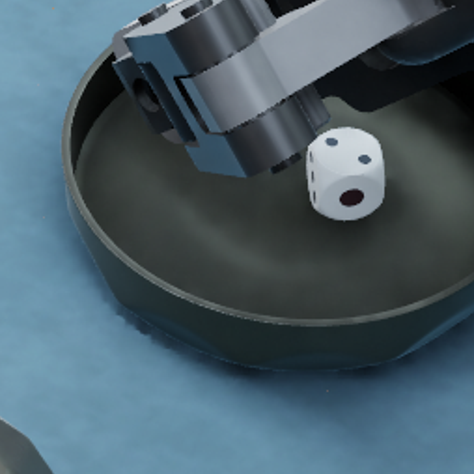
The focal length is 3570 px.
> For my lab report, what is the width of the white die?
0.5 in.
